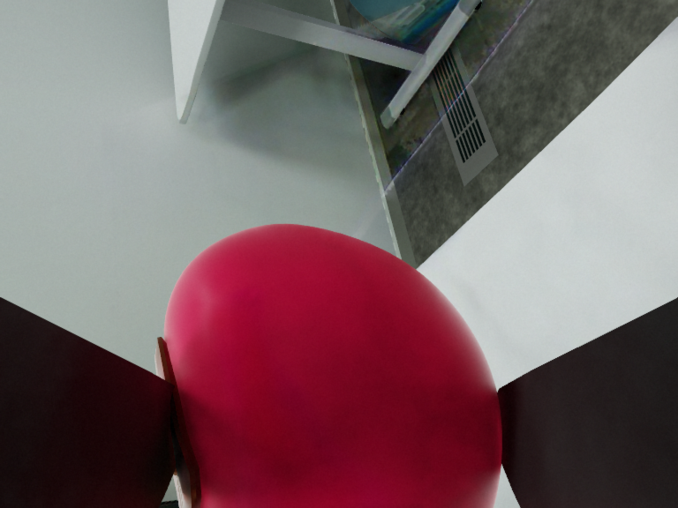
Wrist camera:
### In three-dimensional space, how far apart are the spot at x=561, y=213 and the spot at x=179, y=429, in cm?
29.3 centimetres

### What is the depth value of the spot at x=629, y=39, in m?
1.096 metres

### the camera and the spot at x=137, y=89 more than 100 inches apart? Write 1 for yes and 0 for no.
0

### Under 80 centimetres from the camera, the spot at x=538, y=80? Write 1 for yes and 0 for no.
0

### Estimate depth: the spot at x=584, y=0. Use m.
1.195 metres

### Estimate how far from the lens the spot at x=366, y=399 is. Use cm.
7.9 centimetres

